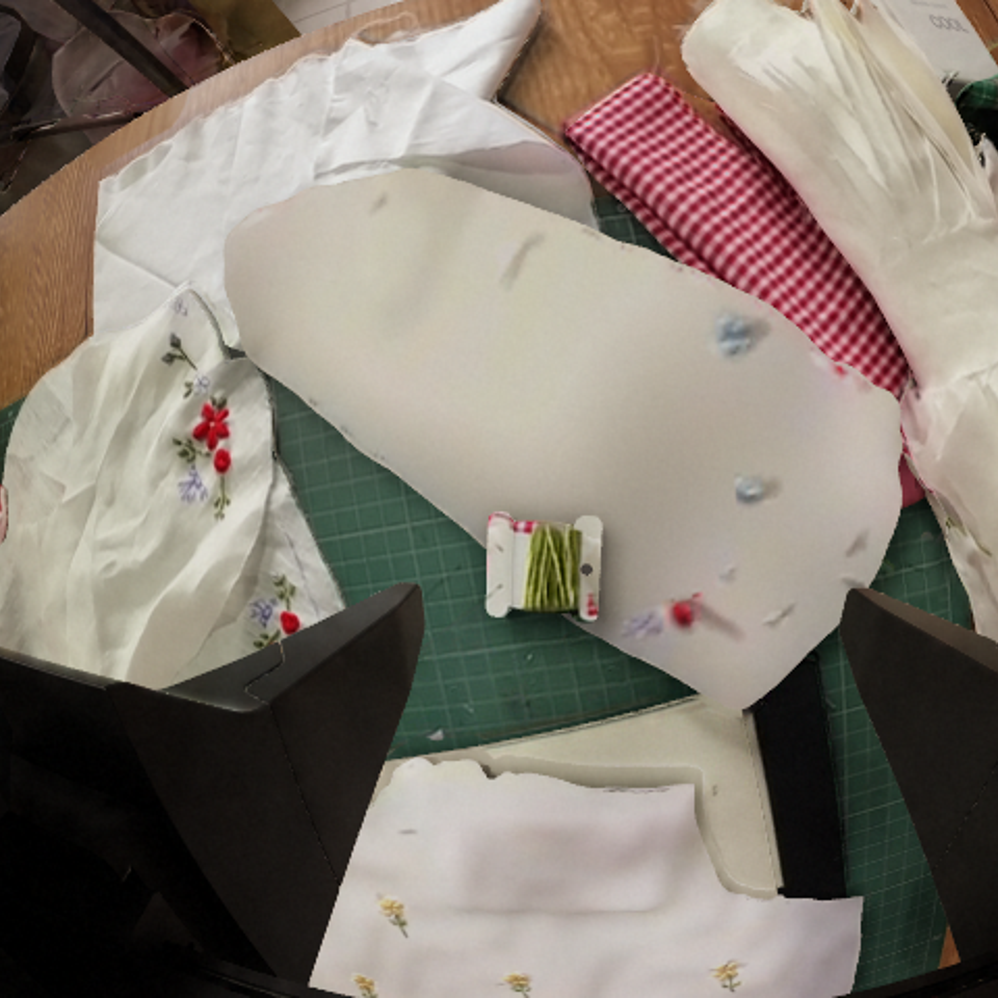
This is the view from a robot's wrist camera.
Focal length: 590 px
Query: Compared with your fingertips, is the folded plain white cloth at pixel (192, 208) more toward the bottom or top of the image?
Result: The folded plain white cloth at pixel (192, 208) is nearer the top of the image than the fingertips.
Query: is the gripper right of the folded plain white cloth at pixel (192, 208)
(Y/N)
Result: Y
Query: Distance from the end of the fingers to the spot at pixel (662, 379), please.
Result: About 11.0 cm straight-line.
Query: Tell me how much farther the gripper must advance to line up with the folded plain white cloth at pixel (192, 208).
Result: 15.3 cm more.
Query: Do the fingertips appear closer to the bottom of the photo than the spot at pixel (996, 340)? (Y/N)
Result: Y.
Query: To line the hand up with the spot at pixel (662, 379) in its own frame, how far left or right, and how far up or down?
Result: The gripper should go 1.6 cm right and 3.1 cm up.
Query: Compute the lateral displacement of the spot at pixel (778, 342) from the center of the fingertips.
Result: 5.8 cm right, roughly.
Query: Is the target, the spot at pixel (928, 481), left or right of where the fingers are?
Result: It's right for the spot at pixel (928, 481).
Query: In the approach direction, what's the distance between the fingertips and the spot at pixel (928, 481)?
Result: Something like 7.6 cm.
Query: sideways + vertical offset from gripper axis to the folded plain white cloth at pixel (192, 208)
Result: Shift 19.9 cm left and 11.7 cm up.
